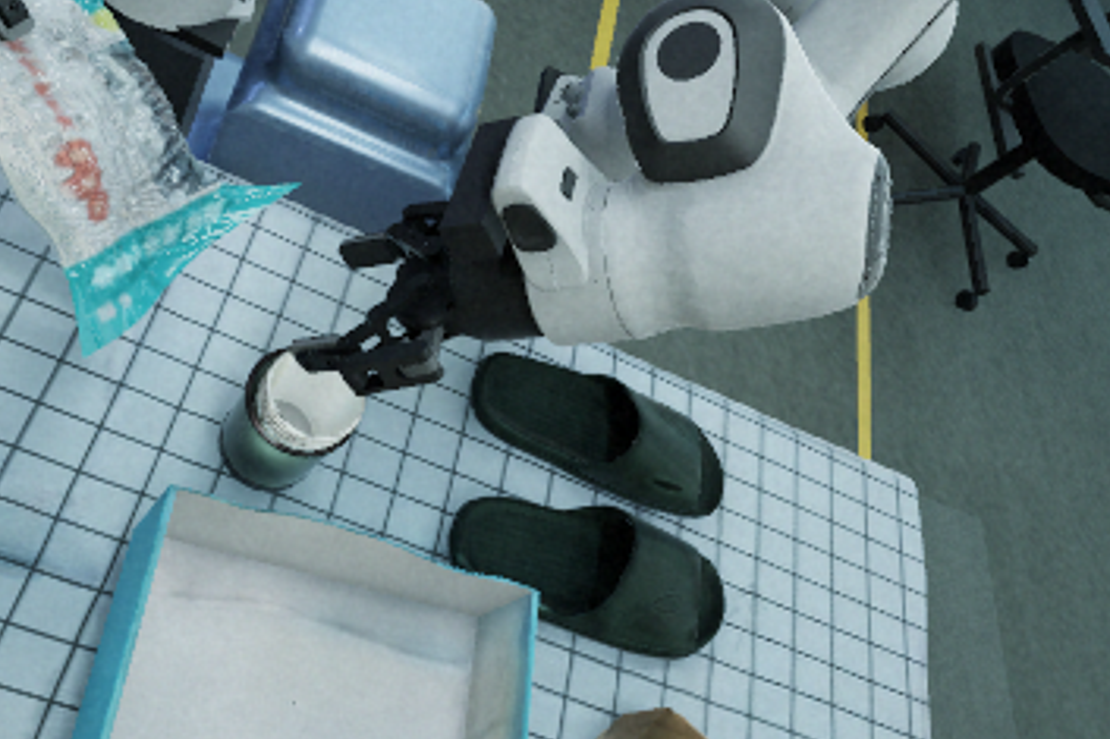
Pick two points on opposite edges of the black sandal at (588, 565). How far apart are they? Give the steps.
Physical span ~ 11.3 cm
Opposite edges: (564, 631), (611, 506)
Span in pixels = sqrt((611 - 564)**2 + (631 - 506)**2) = 134 px
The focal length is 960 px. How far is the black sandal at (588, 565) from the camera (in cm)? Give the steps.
Distance from the camera = focal length * physical span / span in pixels = 960 * 11.3 / 134 = 81.0 cm
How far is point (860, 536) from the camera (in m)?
1.011
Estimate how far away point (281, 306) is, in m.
0.831
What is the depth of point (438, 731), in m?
0.723
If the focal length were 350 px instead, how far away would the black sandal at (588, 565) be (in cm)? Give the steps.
Distance from the camera = focal length * physical span / span in pixels = 350 * 11.3 / 134 = 29.5 cm
